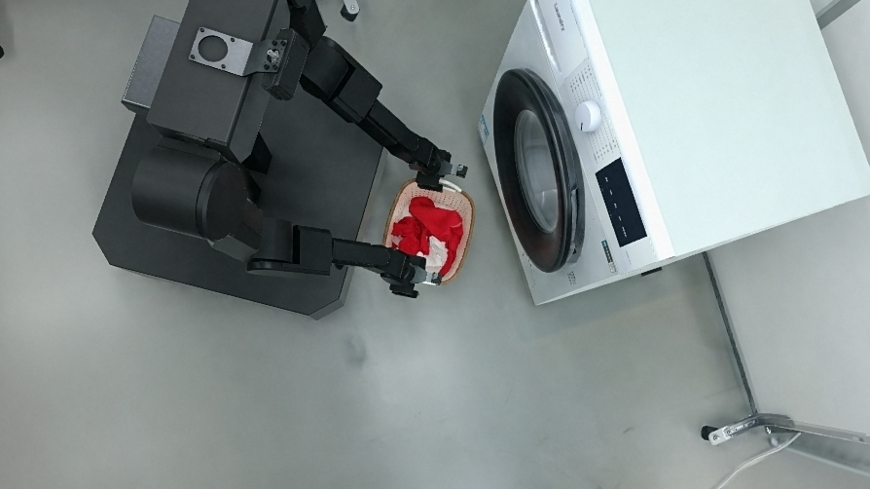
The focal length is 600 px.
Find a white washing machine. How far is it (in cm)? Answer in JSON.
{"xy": [624, 138], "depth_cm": 107.2}
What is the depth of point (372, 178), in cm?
159.4
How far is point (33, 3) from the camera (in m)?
1.71
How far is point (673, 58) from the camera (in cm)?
110.7
